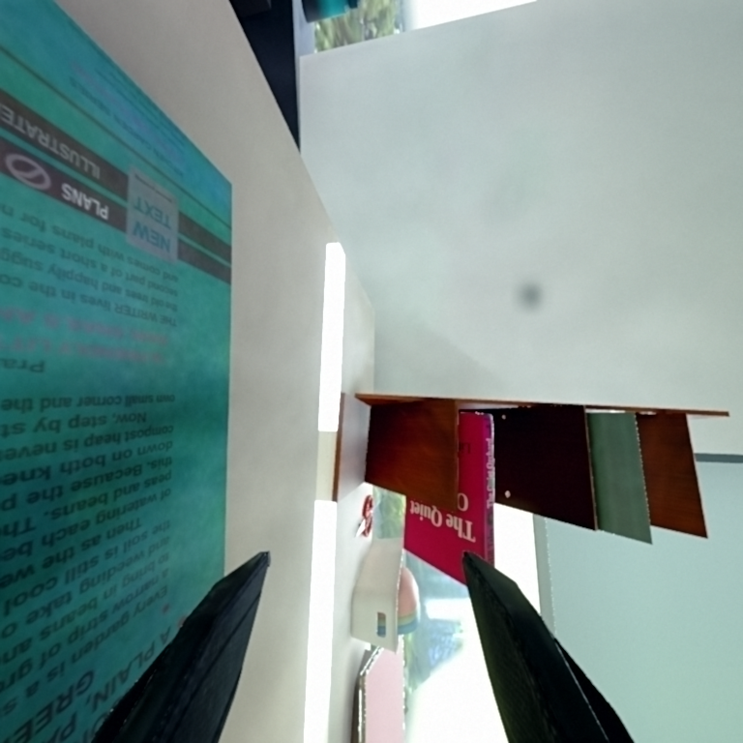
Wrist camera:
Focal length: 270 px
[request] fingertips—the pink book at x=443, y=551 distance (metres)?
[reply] 0.40 metres.
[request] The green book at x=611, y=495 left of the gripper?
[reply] No.
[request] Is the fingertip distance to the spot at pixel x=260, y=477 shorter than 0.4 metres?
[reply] Yes.
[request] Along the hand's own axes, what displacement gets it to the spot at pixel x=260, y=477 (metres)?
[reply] Left by 0.09 metres, down by 0.06 metres and forward by 0.14 metres.
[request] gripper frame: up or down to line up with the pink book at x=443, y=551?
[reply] Down.
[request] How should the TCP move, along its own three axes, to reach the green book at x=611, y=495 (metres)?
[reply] Right by 0.33 metres, down by 0.17 metres and forward by 0.24 metres.
